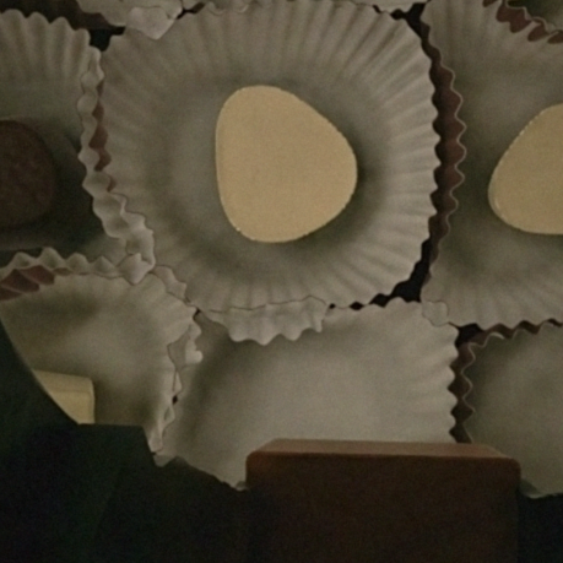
For this image, determine the depth of the surface at 308,517. Answer in mm.
That's 104 millimeters.

depth of the surface at 380,341
Answer in mm.
Roughly 188 millimeters from the viewpoint.

Give me the depth of the surface at 418,540. Answer in mm.
103 millimeters, roughly.

Depth of the surface at 449,63 from the viewer? Answer in mm.
About 186 millimeters from the camera.

I'm wondering how far the surface at 308,517 is from the surface at 418,540. Answer in mm.
Straight line: 15 millimeters.

What's the distance from my viewpoint to the surface at 487,136? Answer in mm.
The depth is 192 millimeters.

Check whether the distance from the camera to the surface at 372,187 exceeds 300 millimeters.
no

depth of the surface at 395,236
Answer in mm.
I'd say 174 millimeters.

